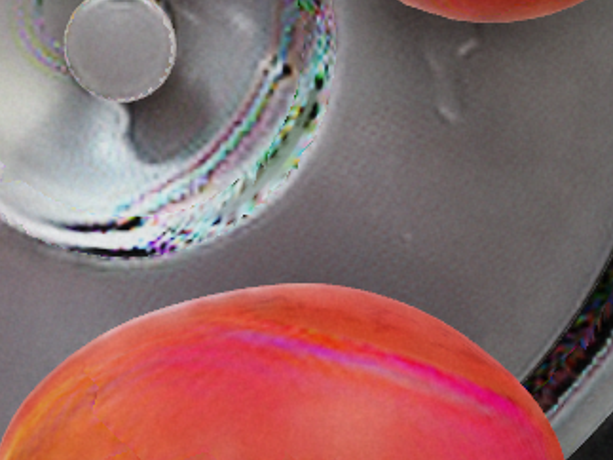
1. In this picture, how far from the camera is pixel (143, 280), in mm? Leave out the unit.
176
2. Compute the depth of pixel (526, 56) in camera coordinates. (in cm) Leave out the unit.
17.1
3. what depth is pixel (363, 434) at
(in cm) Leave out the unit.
9.1
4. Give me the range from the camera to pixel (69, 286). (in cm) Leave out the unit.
17.6
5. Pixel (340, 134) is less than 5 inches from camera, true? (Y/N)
N
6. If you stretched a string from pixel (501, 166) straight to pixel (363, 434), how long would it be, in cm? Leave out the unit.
9.4
